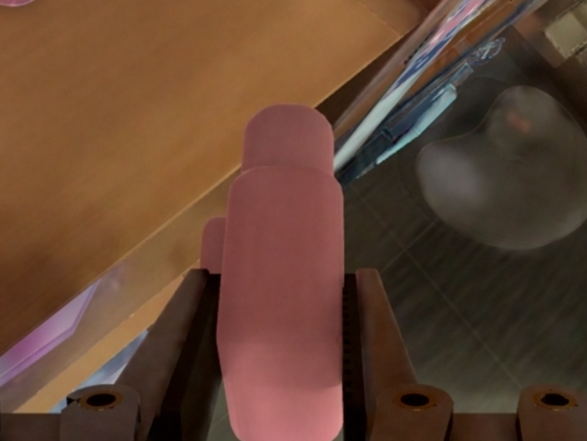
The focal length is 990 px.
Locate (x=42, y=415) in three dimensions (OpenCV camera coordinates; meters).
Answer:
(-0.036, 0.028, 0.145)

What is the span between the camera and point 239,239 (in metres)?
0.202

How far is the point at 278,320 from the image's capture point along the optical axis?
18.9 cm

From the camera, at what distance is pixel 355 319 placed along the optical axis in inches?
7.15

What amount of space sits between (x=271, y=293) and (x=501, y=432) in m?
0.066

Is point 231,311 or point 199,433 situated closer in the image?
point 199,433

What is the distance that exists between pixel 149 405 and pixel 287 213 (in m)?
0.068

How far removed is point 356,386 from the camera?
0.154 m

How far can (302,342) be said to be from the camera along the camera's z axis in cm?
18.7

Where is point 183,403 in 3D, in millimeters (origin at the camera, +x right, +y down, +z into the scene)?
(-17, 28, 152)

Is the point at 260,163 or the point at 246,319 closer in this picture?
the point at 246,319

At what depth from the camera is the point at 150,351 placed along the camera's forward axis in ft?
0.547

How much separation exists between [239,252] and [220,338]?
0.019m

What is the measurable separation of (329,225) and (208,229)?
27 millimetres

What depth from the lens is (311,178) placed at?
0.211 meters

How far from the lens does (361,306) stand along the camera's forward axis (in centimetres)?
18.6

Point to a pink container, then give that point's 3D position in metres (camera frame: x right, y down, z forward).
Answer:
(279, 356), at (-0.003, 0.026, 0.188)

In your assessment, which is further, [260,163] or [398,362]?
[260,163]
